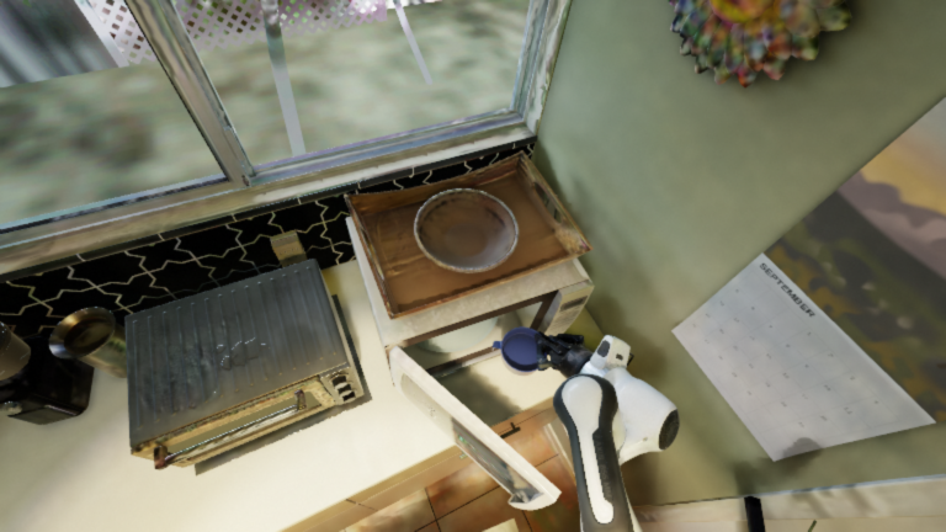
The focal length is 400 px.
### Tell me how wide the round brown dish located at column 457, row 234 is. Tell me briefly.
Maybe 25.0 centimetres.

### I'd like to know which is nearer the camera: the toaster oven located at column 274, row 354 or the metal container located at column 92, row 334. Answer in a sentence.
That would be the toaster oven.

